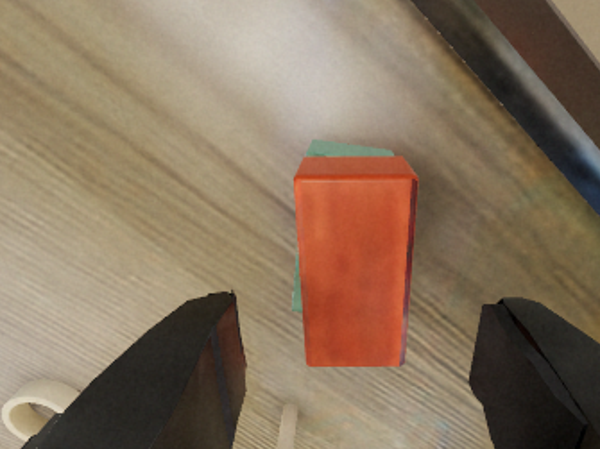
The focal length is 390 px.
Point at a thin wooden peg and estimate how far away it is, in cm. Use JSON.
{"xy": [289, 428], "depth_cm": 22.5}
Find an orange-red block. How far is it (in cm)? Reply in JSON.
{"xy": [375, 267], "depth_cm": 10.3}
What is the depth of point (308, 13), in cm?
15.3
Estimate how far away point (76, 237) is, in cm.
19.3
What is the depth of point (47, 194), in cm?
18.3
